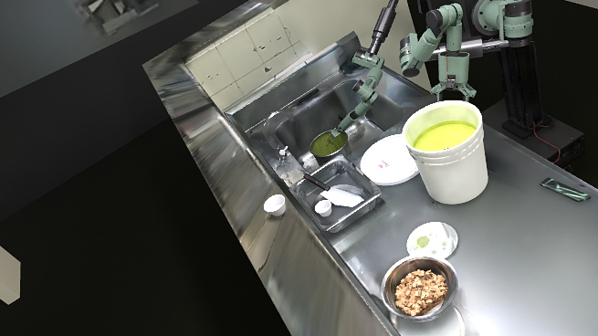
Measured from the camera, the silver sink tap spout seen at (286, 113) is 228 cm away.
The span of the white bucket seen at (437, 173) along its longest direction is 35 cm.
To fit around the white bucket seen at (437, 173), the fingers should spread 23 cm.
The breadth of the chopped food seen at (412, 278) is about 15 cm.
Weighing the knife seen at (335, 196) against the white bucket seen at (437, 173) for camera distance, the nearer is the white bucket.
